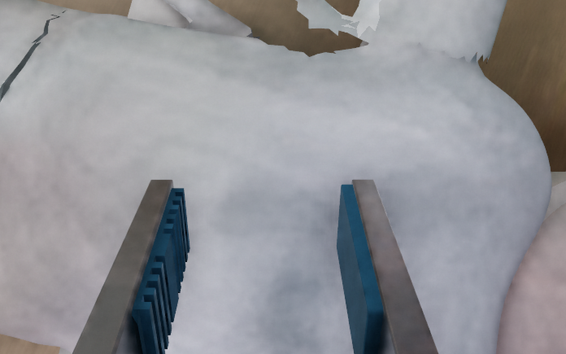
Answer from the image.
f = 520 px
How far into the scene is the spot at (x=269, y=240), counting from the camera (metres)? 0.166
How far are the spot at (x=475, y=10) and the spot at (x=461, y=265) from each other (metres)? 0.091
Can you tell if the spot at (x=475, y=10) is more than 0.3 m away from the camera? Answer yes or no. No
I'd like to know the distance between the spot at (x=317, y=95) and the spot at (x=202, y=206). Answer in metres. 0.052
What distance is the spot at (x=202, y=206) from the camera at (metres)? 0.169
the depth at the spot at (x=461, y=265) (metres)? 0.162
